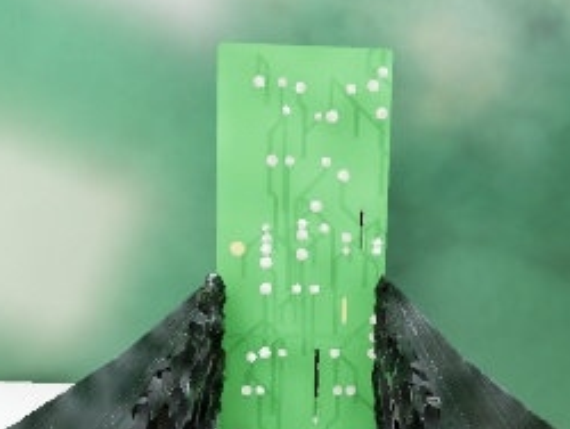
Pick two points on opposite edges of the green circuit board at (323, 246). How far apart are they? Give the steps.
Physical size ≈ 3.6 cm
Edge pixels: (217, 246), (385, 246)
Size in the image = 385 - 217 = 168 px
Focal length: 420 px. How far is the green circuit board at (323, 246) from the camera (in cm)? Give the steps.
Distance = focal length * physical size / size in the image = 420 * 3.6 / 168 = 9.0 cm
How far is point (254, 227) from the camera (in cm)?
8.9
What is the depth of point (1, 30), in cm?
15.2
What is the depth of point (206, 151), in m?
0.16
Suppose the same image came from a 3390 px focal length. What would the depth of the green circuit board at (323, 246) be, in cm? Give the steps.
Distance = focal length * physical size / size in the image = 3390 * 3.6 / 168 = 72.6 cm
